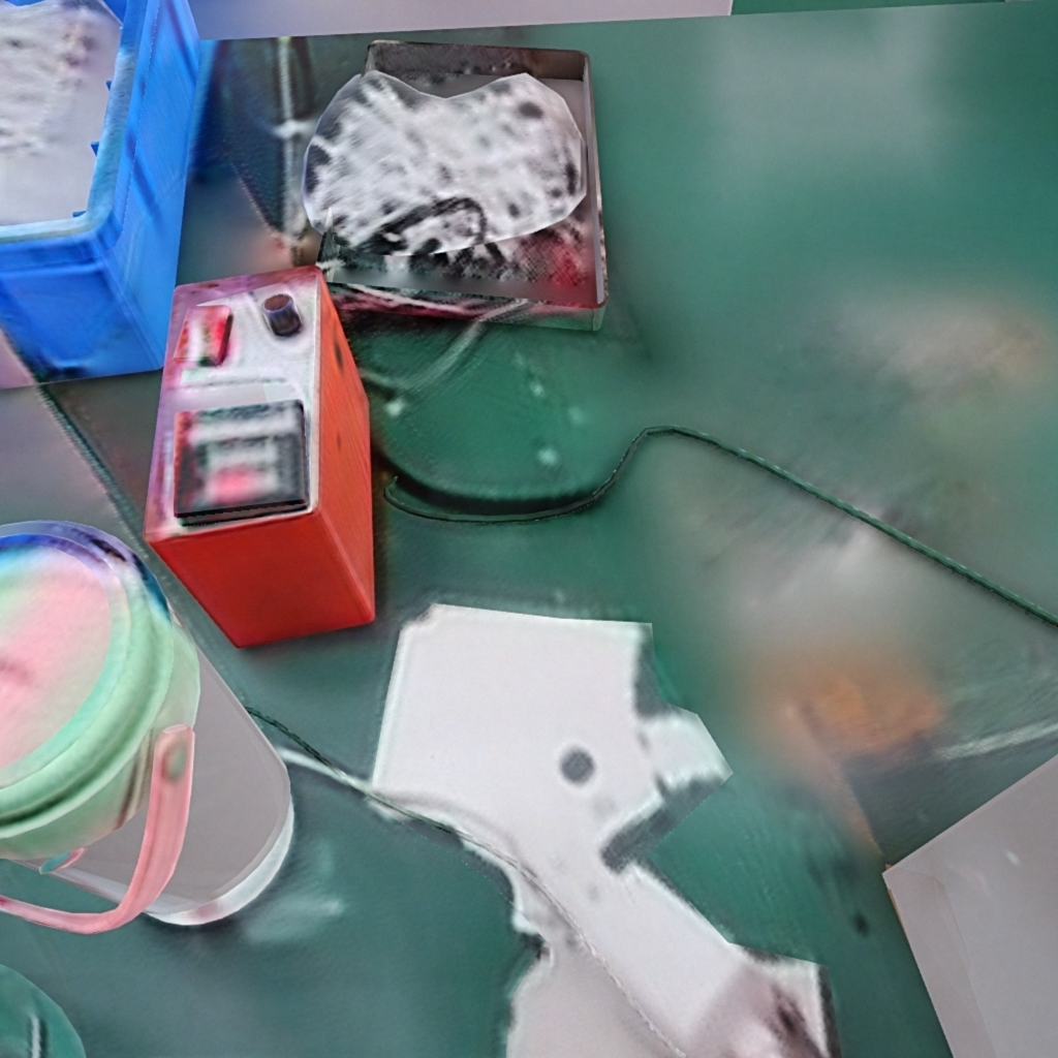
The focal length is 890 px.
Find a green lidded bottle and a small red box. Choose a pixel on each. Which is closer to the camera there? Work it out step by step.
Green lidded bottle: pixel (172, 862), depth ~ 24.4 cm
Small red box: pixel (275, 374), depth ~ 38.6 cm
Comparison: 24.4 < 38.6
Closer: green lidded bottle
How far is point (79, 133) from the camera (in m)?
0.61
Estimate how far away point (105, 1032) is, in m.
0.34
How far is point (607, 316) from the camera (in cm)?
54.2
